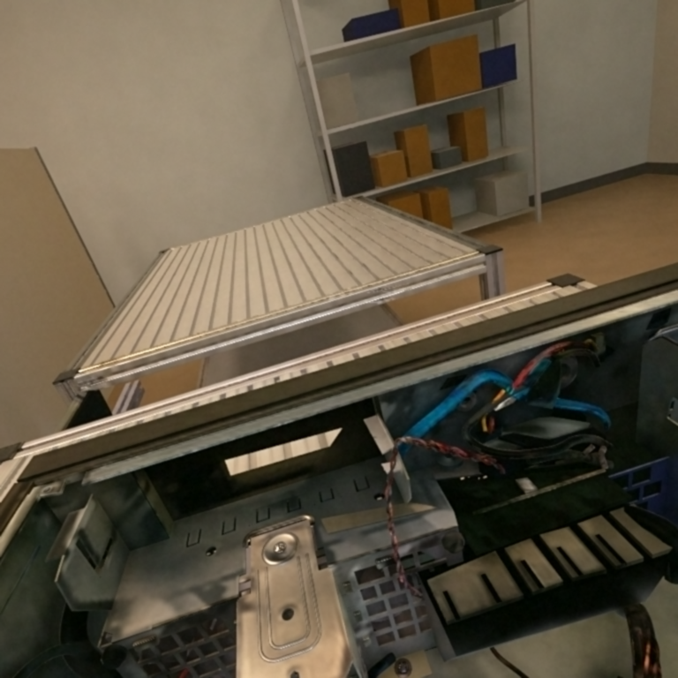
(1) From where the camera is, is pixel [249, 252] the more distant one compared to pixel [42, 655]? Yes or no?
Solution: Yes
(2) How far does the camera sit from pixel [421, 379]?
Solution: 236 millimetres
(3) Given pixel [25, 627] and pixel [580, 448], return the one closer to the camera.
Solution: Pixel [25, 627]
(4) Say the depth of pixel [670, 366].
Solution: 223 millimetres
(5) Could you tell me how far apart pixel [670, 366] and pixel [421, 379] really are?
Solution: 125 millimetres
(6) How far is pixel [580, 448] located from pixel [42, 655]?
Solution: 285 millimetres
